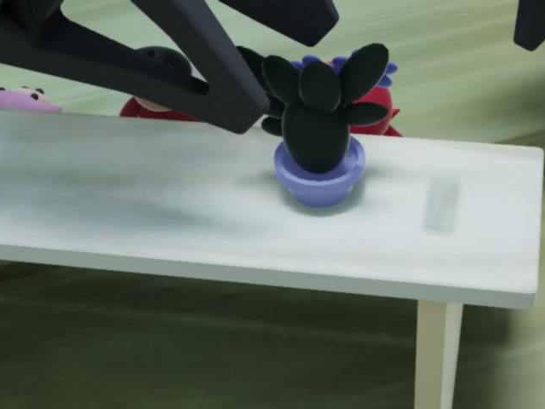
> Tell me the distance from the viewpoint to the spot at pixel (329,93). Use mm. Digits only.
336
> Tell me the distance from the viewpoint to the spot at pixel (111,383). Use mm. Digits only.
538
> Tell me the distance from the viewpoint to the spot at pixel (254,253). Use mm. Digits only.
351
